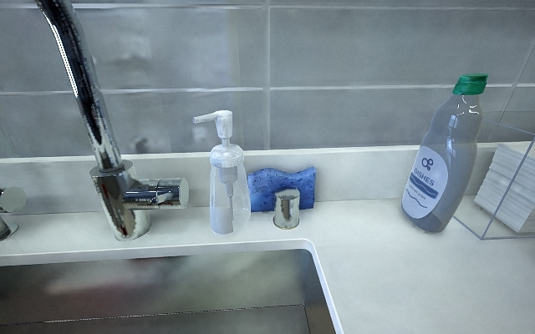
How wide is the metal sink fitting cap at pixel column 285, row 220, for grasping purposes? Answer in a sentence.
For the metal sink fitting cap at pixel column 285, row 220, the width is 1.5 inches.

If you measured from the camera, would the large chrome faucet at pixel column 58, row 13 or the faucet handle at pixel column 170, row 192 be closer? Answer in a sentence.
In the depth comparison of the large chrome faucet at pixel column 58, row 13 and the faucet handle at pixel column 170, row 192, the closer one is the large chrome faucet.

Straight-line distance, the dish soap bottle at pixel column 445, row 190 to the soap dispenser at pixel column 227, row 196? Answer in a sentence.
The dish soap bottle at pixel column 445, row 190 and the soap dispenser at pixel column 227, row 196 are 11.8 inches apart.

Length of the metal sink fitting cap at pixel column 285, row 220 (longest side)? Answer in a sentence.
Measured along its longest side, the metal sink fitting cap at pixel column 285, row 220 is about 2.7 inches.

Check whether the faucet handle at pixel column 170, row 192 measures more than 1.2 inches from side to side.
yes

Give me the longest visible dimension of the dish soap bottle at pixel column 445, row 190. Answer in a sentence.
The maximum extent of the dish soap bottle at pixel column 445, row 190 is roughly 7.8 inches.

what's the real distance the large chrome faucet at pixel column 58, row 13 to the metal sink fitting cap at pixel column 285, row 220
Answer in a sentence.
The straight-line distance between the large chrome faucet at pixel column 58, row 13 and the metal sink fitting cap at pixel column 285, row 220 is 14.1 inches.

